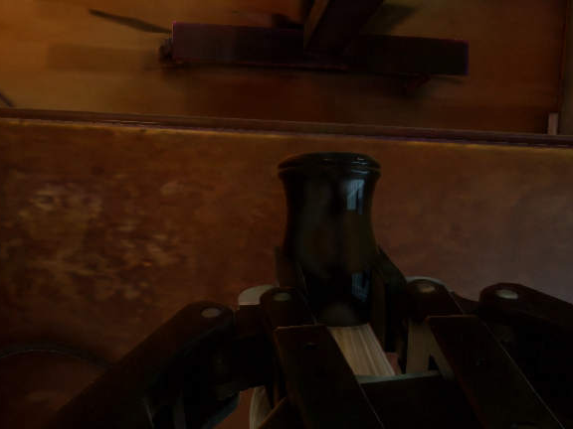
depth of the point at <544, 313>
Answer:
11.3 centimetres
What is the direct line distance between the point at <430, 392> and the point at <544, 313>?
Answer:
4.0 centimetres
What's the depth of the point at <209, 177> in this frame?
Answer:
23.9 centimetres
